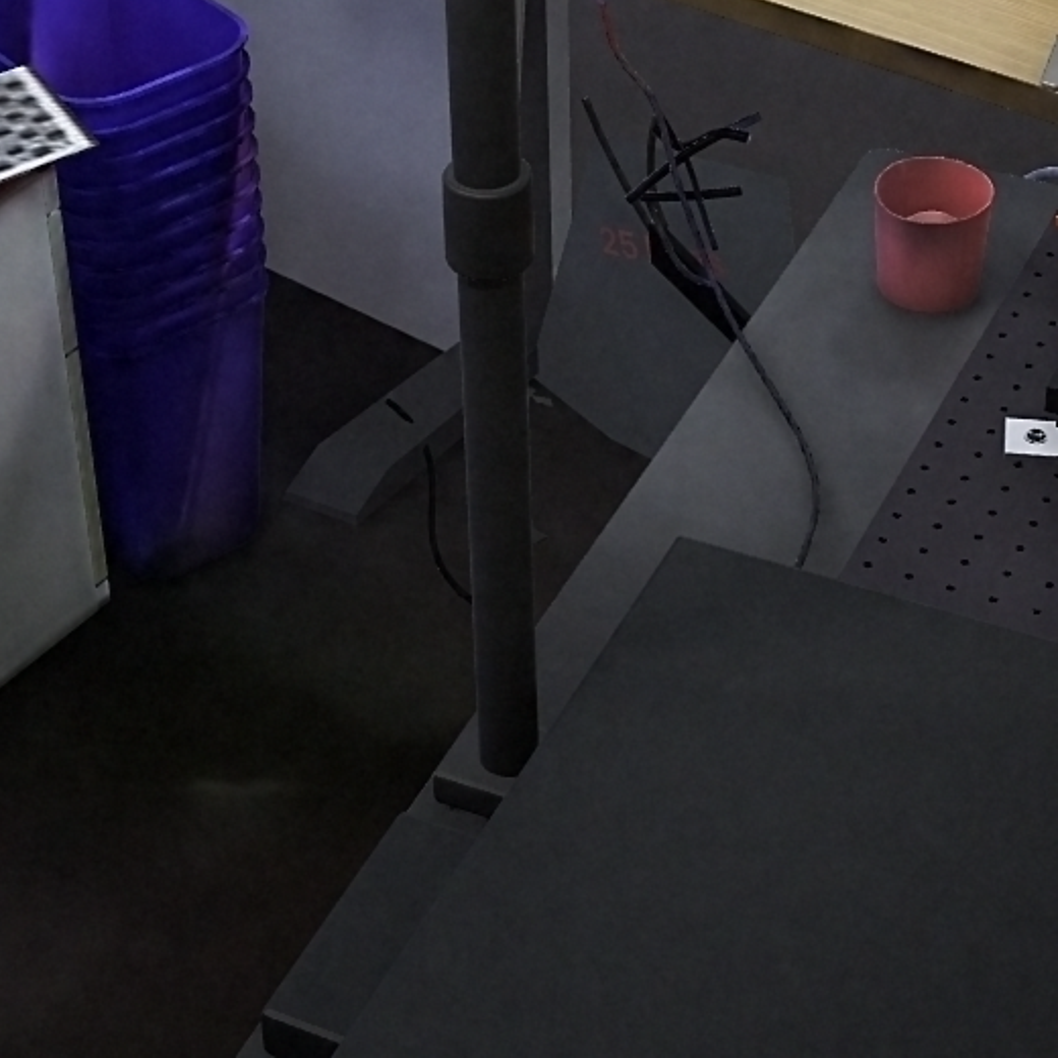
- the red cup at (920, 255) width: 0.07 meters
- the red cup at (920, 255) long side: 0.11 meters
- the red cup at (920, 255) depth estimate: 1.99 meters
